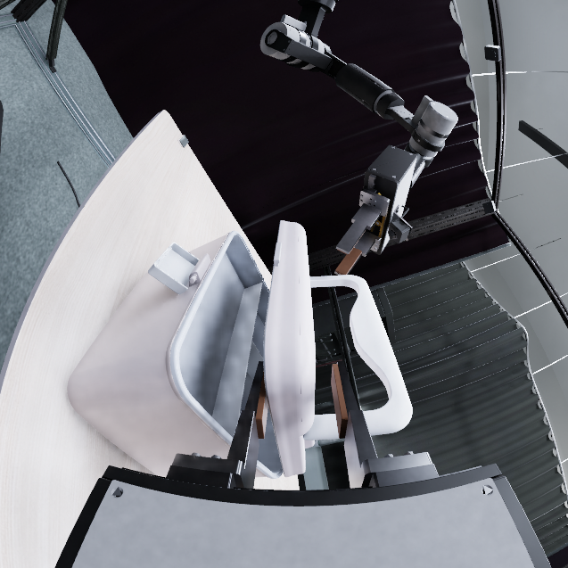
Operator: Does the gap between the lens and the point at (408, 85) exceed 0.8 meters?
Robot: Yes
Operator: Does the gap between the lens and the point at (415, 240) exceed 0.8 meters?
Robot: Yes
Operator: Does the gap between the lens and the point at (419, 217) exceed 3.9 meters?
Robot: No
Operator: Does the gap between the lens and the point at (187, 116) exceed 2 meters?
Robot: No
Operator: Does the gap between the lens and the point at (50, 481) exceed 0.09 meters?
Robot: Yes
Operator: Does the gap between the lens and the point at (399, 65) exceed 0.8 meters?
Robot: Yes
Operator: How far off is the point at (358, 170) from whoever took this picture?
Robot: 1.68 meters
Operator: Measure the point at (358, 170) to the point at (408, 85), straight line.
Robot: 0.64 meters
